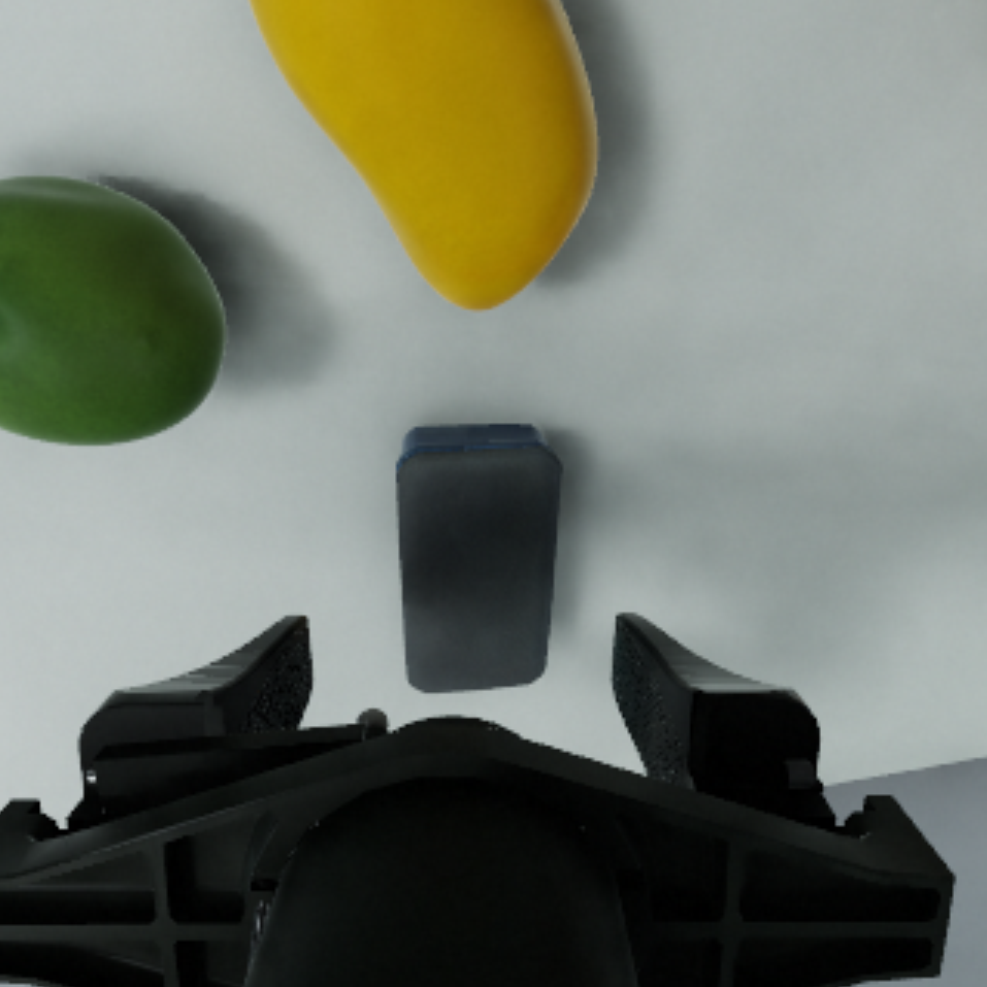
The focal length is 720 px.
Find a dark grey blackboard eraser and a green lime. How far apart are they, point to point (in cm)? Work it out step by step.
Dark grey blackboard eraser: pixel (478, 478), depth ≈ 23.2 cm
Green lime: pixel (100, 270), depth ≈ 17.0 cm
Offset across the image ≈ 10.3 cm
Depth offset = 23.2 − 17.0 = 6.2 cm
Total distance = √(offset across the image² + depth offset²) = √(10.3² + 6.2²) = 12.0 cm
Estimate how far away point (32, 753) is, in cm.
35.1
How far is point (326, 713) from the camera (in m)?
0.333
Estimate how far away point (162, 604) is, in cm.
29.7
